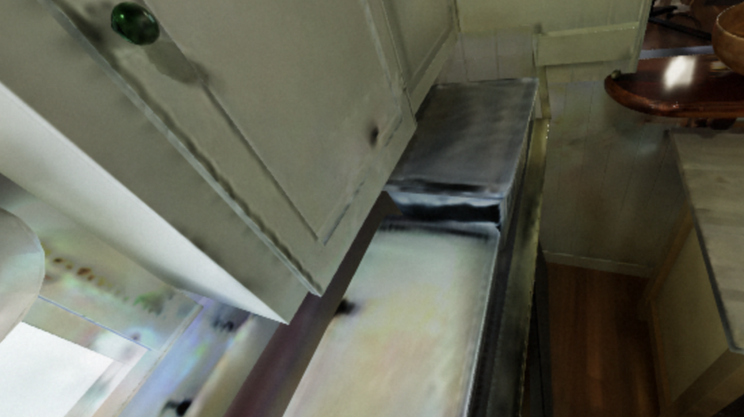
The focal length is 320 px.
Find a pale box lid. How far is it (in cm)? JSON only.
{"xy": [399, 371], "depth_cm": 54.9}
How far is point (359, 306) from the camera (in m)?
0.655
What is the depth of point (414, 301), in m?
0.637
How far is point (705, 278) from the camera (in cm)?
89.1
